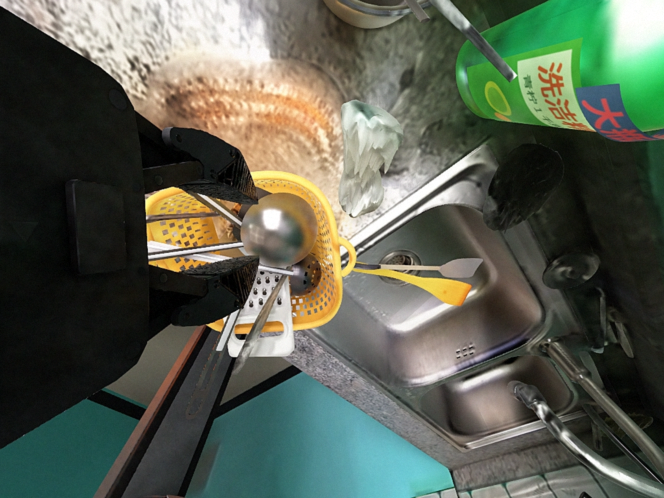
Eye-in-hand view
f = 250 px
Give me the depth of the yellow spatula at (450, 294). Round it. around 63 centimetres
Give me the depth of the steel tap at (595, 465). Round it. around 29 centimetres
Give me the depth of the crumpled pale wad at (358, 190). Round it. around 31 centimetres
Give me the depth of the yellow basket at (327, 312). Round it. around 36 centimetres
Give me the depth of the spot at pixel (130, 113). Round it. around 7 centimetres
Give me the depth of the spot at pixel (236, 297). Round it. around 15 centimetres
